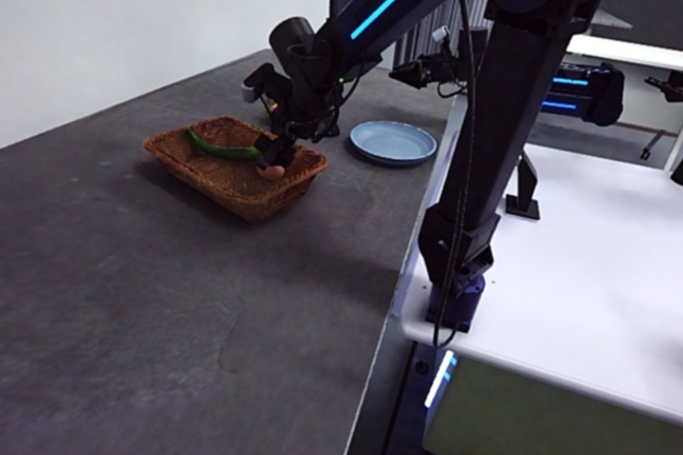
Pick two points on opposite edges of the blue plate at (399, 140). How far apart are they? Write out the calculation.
Actual size: about 19.6 cm
Edges: (350, 136), (435, 150)
Size in pixels = sqrt((435 - 350)^2 + (150 - 136)^2) = 86 px
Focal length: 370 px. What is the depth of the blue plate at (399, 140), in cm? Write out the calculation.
Depth = focal length * actual size / size in pixels = 370 * 19.6 / 86 = 84.3 cm
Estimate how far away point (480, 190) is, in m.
0.351
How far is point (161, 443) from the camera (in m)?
0.340
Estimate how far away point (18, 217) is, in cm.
55.6
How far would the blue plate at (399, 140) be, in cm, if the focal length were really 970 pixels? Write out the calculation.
Depth = focal length * actual size / size in pixels = 970 * 19.6 / 86 = 221.1 cm
